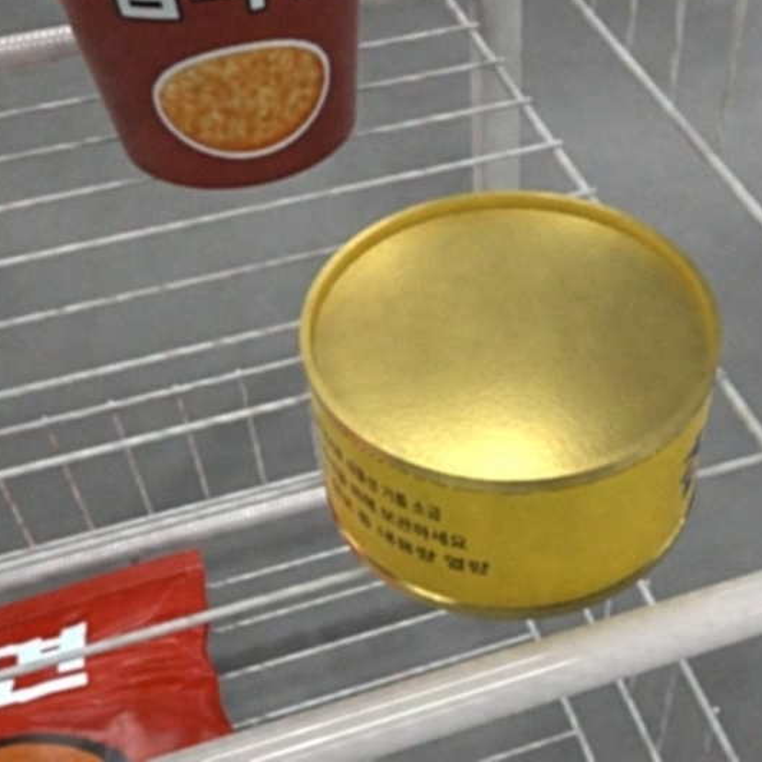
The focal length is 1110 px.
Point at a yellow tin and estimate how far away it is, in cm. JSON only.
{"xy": [531, 405], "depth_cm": 18.5}
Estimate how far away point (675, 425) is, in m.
0.178
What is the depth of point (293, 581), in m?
0.587
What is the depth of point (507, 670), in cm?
18.3
